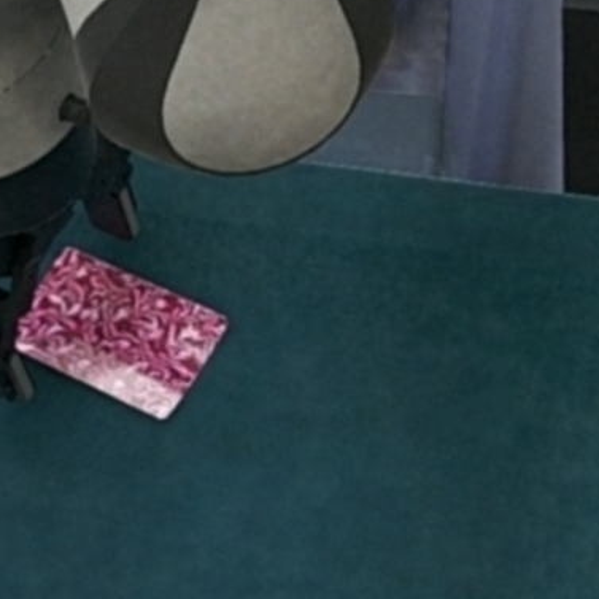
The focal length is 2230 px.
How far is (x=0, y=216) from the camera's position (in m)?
0.838

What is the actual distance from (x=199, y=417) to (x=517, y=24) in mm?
589

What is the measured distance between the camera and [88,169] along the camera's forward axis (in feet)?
2.803

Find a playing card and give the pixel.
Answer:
(65, 326)

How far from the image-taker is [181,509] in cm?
93.2

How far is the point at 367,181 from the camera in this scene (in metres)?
1.003

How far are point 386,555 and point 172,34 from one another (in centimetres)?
32.2

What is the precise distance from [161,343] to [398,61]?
30.5cm

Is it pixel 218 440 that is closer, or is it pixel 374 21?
pixel 374 21

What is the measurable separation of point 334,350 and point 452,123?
1.089ft

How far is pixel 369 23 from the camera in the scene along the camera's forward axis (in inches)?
26.90

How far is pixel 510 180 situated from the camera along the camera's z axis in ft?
4.626

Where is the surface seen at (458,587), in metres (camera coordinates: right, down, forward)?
(0.064, 0.116, 0.902)

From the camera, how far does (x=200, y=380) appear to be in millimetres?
962

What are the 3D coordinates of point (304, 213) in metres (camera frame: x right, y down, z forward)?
(0.002, -0.038, 0.998)

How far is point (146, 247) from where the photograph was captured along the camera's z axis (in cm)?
99.8
